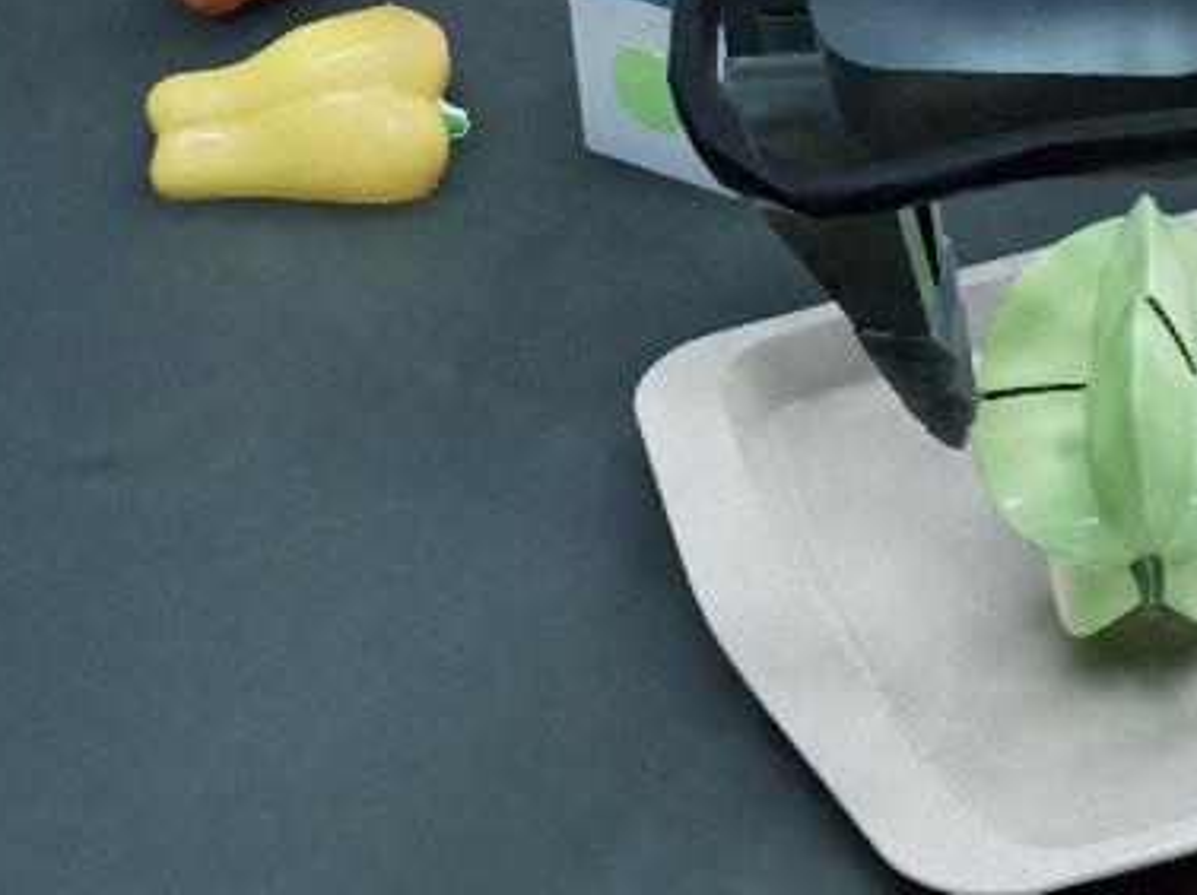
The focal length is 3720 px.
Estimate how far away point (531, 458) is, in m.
0.606
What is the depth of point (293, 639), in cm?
56.8
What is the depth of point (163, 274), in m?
0.662
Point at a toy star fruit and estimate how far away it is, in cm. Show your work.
Location: (1179, 518)
Edges: (1066, 628), (1172, 339)
Size in pixels = √((1172 - 1066)² + (628 - 339)²) = 308 px
Actual size ≈ 4.5 cm
Depth = focal length · actual size / size in pixels = 3720 · 4.5 / 308 = 54.4 cm
